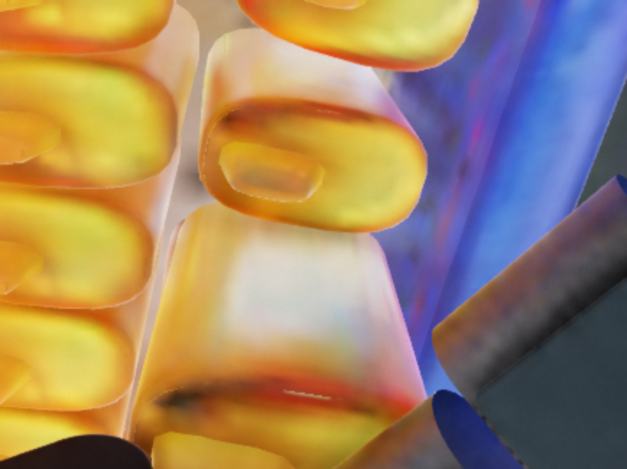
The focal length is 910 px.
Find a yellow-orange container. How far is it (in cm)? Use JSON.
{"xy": [298, 163], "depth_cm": 15.4}
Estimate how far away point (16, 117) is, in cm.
15.3
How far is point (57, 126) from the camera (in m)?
0.155
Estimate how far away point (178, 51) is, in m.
0.182
